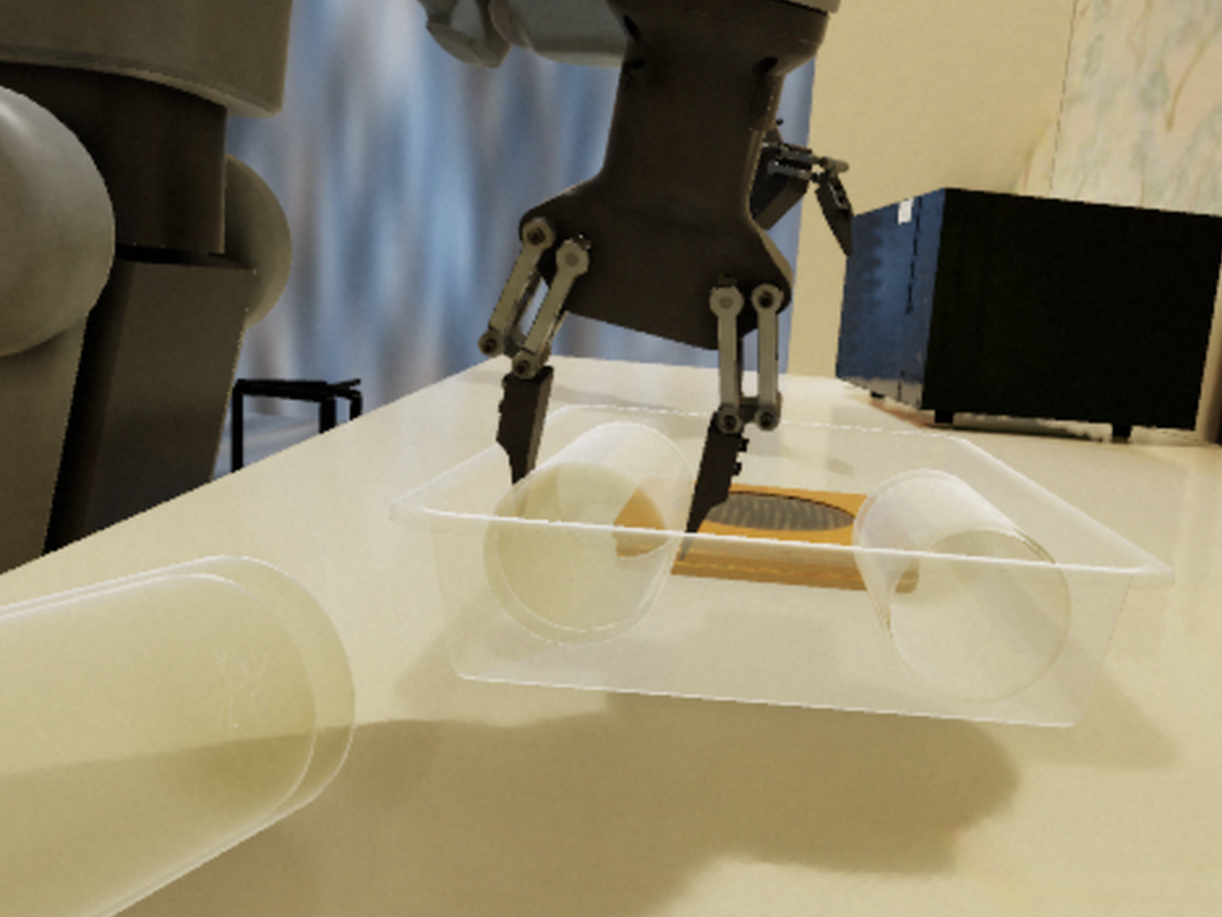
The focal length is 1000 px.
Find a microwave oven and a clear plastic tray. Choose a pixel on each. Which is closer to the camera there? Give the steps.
Microwave oven: pixel (915, 275), depth ≈ 127.3 cm
Clear plastic tray: pixel (802, 633), depth ≈ 31.8 cm
Depths: 31.8 < 127.3
Answer: clear plastic tray
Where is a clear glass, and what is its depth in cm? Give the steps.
Location: (103, 714)
Edges: (0, 607), (161, 888)
Apparent size = √((161 − 0)² + (888 − 607)²) = 324 px
Physical size ≈ 5.9 cm
Depth = focal length × physical size / apparent size = 1000 × 5.9 / 324 = 18.2 cm
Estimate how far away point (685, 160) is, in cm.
30.6
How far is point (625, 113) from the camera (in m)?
0.31
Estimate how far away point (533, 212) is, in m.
0.33
